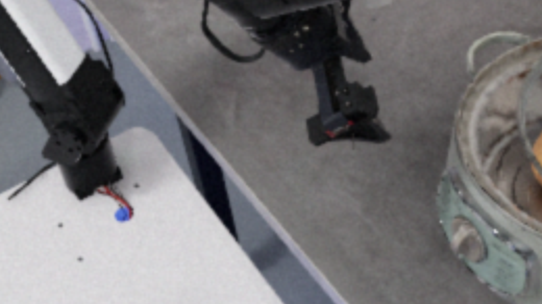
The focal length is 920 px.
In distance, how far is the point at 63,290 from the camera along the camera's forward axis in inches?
35.22

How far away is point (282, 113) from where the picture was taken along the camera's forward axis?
1.022 metres

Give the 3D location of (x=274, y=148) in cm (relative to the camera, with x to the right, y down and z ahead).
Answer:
(0.2, -0.4, 99.2)

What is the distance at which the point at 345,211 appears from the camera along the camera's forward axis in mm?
934

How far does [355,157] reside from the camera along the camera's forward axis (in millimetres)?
975

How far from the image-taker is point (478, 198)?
2.550ft

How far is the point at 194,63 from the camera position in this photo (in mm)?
1085

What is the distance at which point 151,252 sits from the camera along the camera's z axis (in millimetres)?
917

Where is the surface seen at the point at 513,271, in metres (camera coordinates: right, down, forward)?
(0.192, 0.094, 0.774)

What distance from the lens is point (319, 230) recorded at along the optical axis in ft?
3.028

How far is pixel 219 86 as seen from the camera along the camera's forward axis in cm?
105.8
